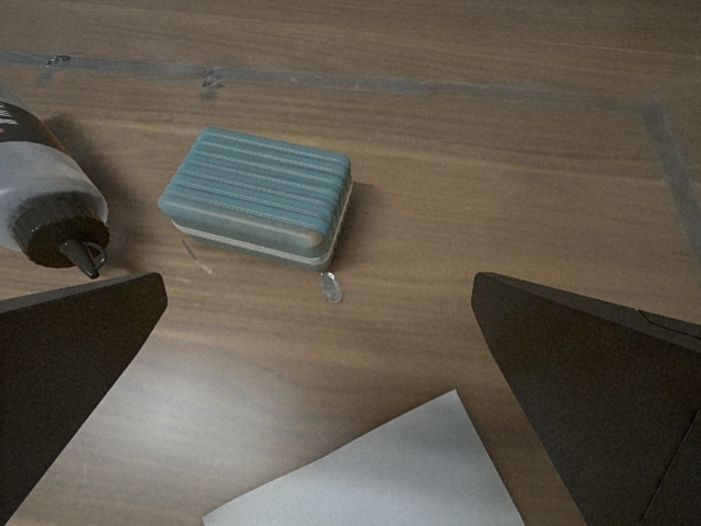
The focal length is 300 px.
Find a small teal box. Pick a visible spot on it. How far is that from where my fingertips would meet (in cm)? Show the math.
Where the fingertips would meet: pixel (319, 291), depth ≈ 8.4 cm
Small teal box: pixel (287, 193), depth ≈ 18.2 cm
Ahead = object depth − fingertip depth = 18.2 − 8.4 = 9.8 cm
Right of the fingertips ≈ -3.0 cm
Down from the fingertips ≈ -5.1 cm
Distance = √(ahead² + right² + down²) = √(9.8² + (-3.0)² + (-5.1)²) = 11.4 cm
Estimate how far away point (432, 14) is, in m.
0.34
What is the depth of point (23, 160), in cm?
18.1
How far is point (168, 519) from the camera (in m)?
0.16
